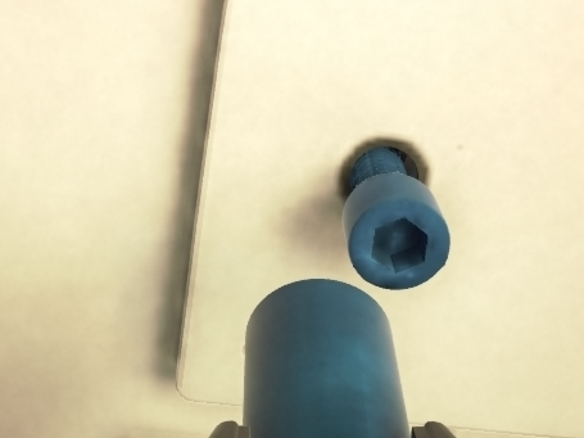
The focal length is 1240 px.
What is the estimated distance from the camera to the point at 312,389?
0.113m

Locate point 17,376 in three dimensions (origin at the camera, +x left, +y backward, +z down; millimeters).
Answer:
(42, -190, 24)

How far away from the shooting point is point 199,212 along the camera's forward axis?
16.8 cm

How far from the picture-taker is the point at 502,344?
0.590 feet

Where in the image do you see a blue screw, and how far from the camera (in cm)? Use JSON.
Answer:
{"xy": [379, 222], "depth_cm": 14.8}

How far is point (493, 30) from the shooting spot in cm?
15.8

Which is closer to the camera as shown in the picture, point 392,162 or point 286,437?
point 286,437

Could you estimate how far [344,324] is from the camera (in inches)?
4.89

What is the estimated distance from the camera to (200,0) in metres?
0.163

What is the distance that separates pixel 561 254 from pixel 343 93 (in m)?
0.040

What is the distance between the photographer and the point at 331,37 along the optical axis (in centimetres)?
15.7

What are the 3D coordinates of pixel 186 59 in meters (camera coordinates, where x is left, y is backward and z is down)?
(0.014, -0.167, -0.021)

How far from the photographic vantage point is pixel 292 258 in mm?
172

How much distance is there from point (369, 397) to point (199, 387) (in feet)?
0.235

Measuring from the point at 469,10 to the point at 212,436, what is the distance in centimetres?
7.4

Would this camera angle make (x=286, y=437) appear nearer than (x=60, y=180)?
Yes

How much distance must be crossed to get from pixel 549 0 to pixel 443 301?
45 millimetres
